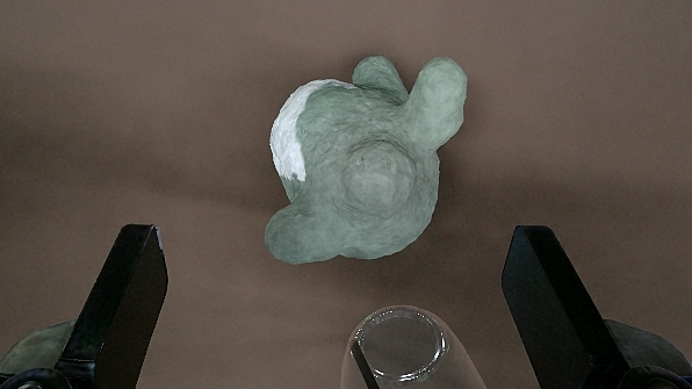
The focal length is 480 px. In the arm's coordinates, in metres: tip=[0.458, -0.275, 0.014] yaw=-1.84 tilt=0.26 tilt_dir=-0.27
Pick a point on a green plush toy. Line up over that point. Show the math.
Green plush toy: pixel (357, 136)
Where the gripper would land: (335, 160)
Error right in the image ≈ 0.008 m
Error up in the image ≈ 0.007 m
Image right, in the arm's axes = (cos(yaw), sin(yaw)) = (cos(-1.84), sin(-1.84)) = (-0.266, -0.964)
Image up, in the arm's axes = (-sin(yaw), cos(yaw)) = (0.964, -0.266)
Move = error right × image right + error up × image up = 0.008 × (-0.266, -0.964) + 0.007 × (0.964, -0.266) = (0.005, -0.010) m
New position = tip + move = (0.458, -0.275) + (0.005, -0.010) = (0.463, -0.285) m
Length of the move = √(0.005² + (-0.010)²) = 0.011 m
Lined up to begin with (within 0.02 m)? 0.011 < 0.02, so yes
